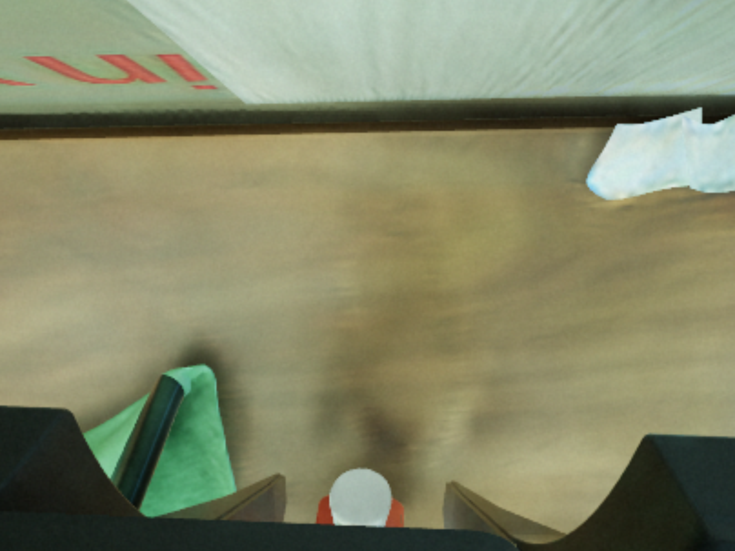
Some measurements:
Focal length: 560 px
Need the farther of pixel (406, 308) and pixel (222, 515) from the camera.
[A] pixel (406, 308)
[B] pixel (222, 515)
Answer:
A
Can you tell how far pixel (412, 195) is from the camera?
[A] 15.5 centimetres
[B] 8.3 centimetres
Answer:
A
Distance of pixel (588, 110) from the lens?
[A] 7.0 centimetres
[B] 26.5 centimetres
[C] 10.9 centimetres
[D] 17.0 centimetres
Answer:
D
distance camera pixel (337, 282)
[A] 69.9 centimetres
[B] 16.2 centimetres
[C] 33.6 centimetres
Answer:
B
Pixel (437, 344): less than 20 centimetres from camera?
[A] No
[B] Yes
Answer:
B
